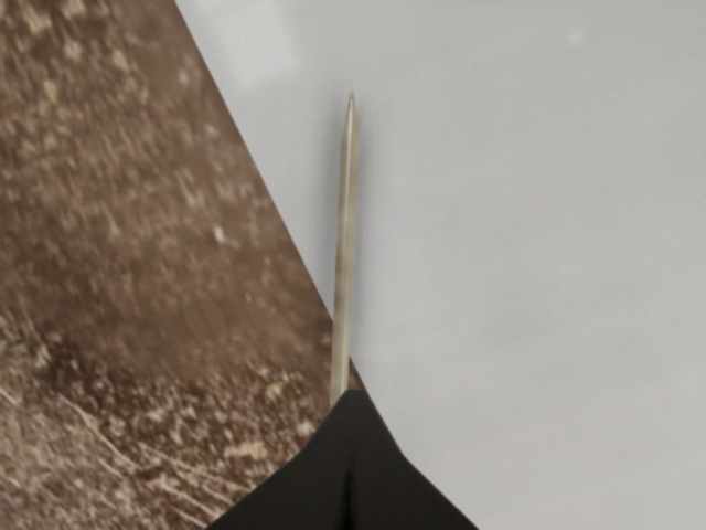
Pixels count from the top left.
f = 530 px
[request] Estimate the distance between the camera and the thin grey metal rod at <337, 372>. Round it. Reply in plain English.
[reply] The thin grey metal rod at <337, 372> has a depth from the camera of 14 cm.
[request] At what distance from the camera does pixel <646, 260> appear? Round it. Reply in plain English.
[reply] The image puts pixel <646, 260> at a depth of 14 cm.
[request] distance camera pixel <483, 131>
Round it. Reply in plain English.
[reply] The distance between the lens and pixel <483, 131> is 13 cm.
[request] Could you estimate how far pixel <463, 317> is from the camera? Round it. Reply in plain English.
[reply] The camera is separated from pixel <463, 317> by 15 cm.
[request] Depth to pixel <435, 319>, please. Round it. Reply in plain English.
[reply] The distance between the lens and pixel <435, 319> is 15 cm.
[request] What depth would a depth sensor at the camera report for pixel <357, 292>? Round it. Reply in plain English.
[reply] From where the picture was taken, pixel <357, 292> is about 14 cm away.
